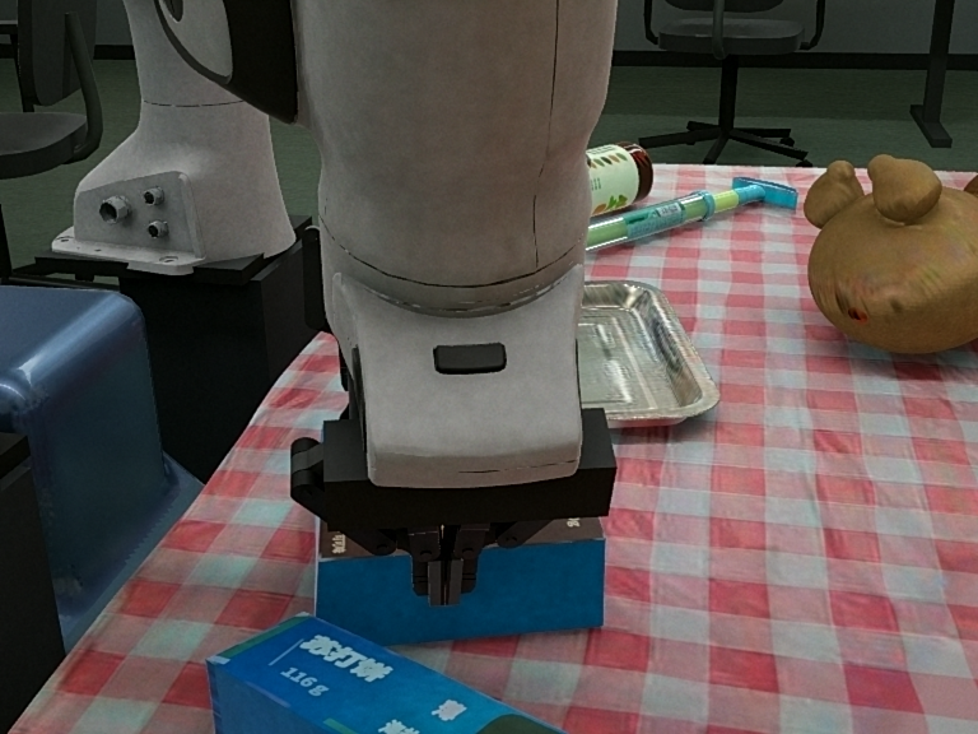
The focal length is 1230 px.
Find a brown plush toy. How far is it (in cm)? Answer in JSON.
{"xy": [908, 265], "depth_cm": 82.8}
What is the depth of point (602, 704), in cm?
54.6
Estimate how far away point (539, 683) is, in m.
0.560
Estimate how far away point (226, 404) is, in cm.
114.9
